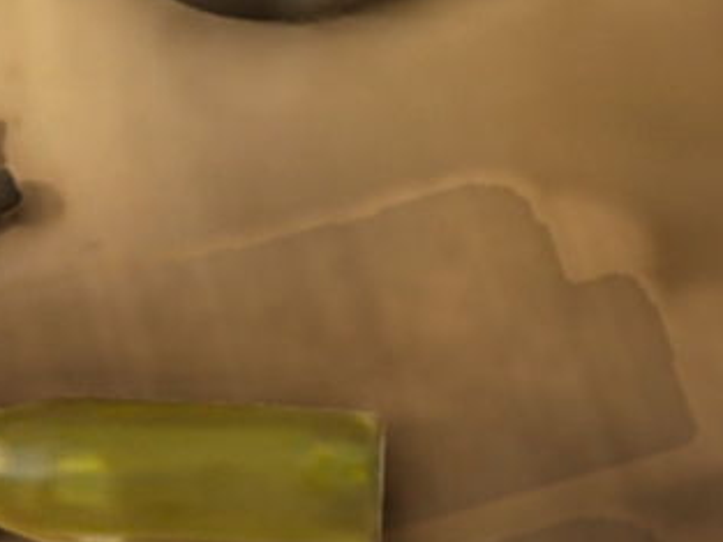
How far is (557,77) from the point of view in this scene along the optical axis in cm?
22.8

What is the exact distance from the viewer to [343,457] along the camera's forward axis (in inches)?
7.59

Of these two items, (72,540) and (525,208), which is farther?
(525,208)

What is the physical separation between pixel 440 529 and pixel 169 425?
38mm

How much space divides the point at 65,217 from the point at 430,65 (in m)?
0.055

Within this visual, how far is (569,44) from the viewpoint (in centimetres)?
23.0

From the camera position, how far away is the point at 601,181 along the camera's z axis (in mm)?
223

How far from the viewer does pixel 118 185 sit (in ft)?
0.739

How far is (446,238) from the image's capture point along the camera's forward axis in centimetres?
22.1

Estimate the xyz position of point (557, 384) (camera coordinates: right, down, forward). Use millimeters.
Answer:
(25, 15, 213)

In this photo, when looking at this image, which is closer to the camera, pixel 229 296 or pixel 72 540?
pixel 72 540

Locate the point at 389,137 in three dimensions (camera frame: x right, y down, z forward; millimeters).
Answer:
(4, -19, 226)

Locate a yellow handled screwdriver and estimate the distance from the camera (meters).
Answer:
[229, 490], 0.192 meters

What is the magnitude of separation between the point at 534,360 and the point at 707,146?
0.039m

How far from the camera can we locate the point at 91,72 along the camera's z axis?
0.231 m

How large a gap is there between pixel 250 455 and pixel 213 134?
54mm

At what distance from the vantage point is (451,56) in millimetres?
230
